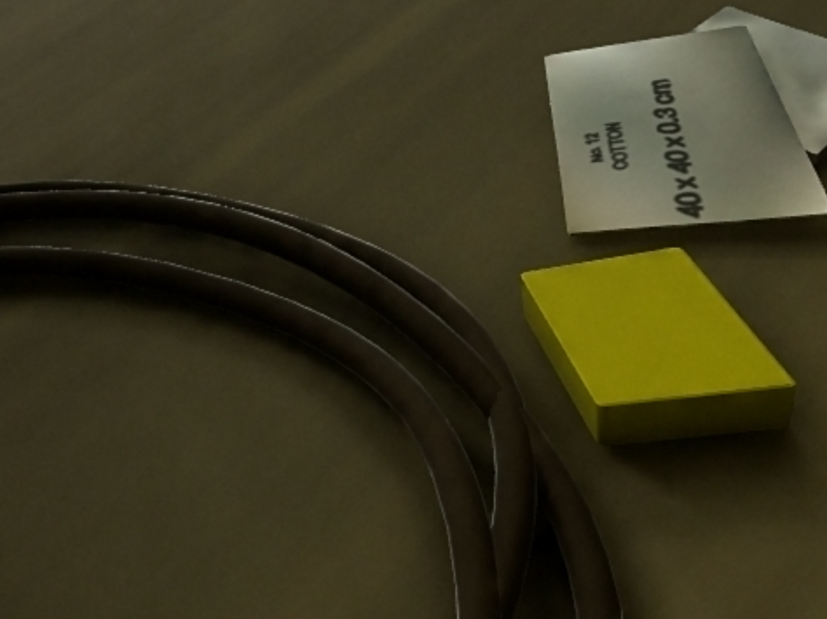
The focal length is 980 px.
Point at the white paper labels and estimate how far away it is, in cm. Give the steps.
Position in the image: (623, 108)
Opposite edges: (556, 151), (790, 119)
Span in the image = sqrt((790 - 556)^2 + (151 - 119)^2) = 236 px
Real span: about 4.1 cm
Depth = focal length * real span / span in the image = 980 * 4.1 / 236 = 17.0 cm
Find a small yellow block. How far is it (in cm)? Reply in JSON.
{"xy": [695, 370], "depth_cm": 13.1}
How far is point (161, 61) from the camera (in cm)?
22.9
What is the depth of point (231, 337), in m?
0.16
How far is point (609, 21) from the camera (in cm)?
21.0
